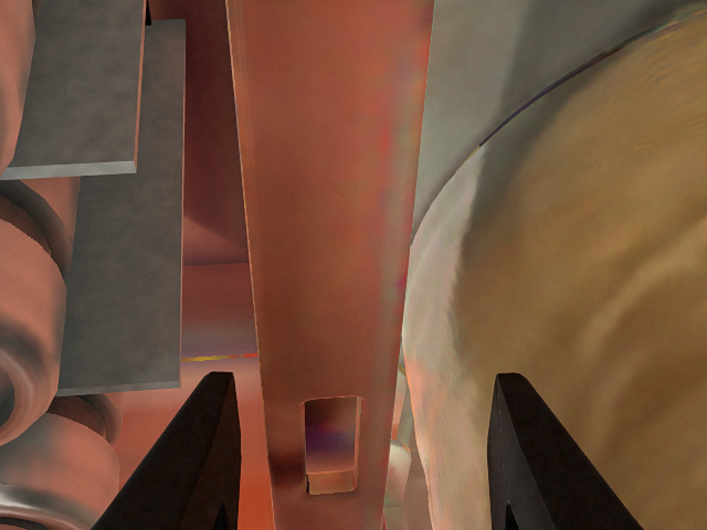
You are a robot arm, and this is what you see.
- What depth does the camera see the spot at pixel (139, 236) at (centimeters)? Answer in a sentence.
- The camera is separated from the spot at pixel (139, 236) by 15cm.
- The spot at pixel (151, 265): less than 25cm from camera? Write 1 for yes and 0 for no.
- 1
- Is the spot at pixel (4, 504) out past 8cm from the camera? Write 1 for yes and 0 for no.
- 1
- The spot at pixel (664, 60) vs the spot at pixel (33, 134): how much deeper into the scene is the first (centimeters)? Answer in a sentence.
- From the camera, the spot at pixel (664, 60) is more distant than the spot at pixel (33, 134) by 9cm.
